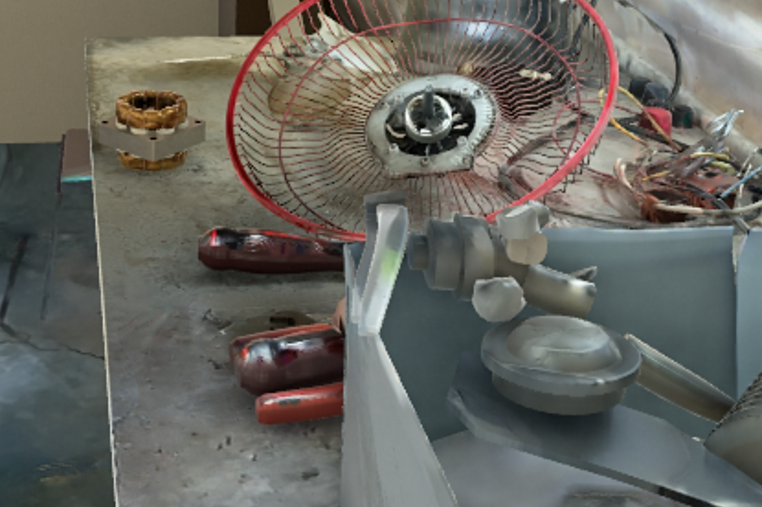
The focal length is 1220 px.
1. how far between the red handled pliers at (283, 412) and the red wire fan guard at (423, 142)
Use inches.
12.7 in
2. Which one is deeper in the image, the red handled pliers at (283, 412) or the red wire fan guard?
the red wire fan guard
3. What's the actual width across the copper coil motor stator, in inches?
2.8 in
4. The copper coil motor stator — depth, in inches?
35.9 in
